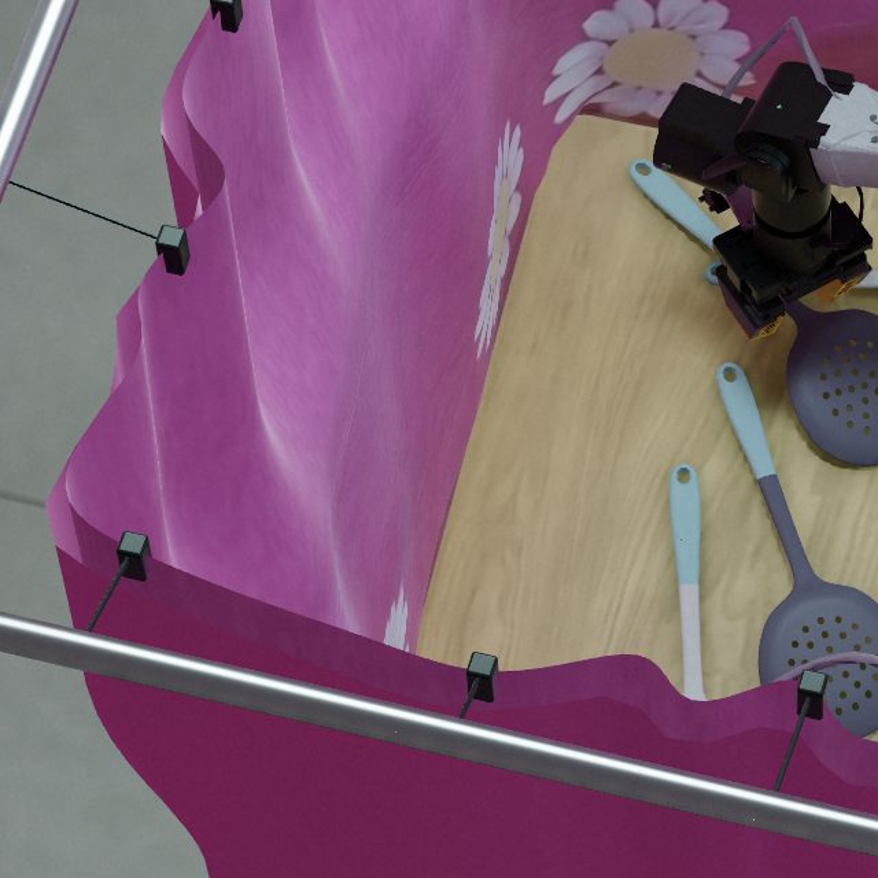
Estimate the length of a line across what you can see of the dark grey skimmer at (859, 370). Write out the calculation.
Physical size: about 12.1 cm
Edges: (854, 308), (867, 466)
Size in pixels = sqrt((867 - 854)^2 + (466 - 308)^2) = 159 px
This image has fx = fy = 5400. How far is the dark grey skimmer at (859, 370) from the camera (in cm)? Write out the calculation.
Distance = focal length * physical size / size in pixels = 5400 * 12.1 / 159 = 410.9 cm
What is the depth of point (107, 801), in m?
4.774
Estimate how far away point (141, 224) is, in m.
5.075
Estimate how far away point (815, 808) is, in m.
2.678
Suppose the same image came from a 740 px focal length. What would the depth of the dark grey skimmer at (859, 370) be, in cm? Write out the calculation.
Distance = focal length * physical size / size in pixels = 740 * 12.1 / 159 = 56.3 cm
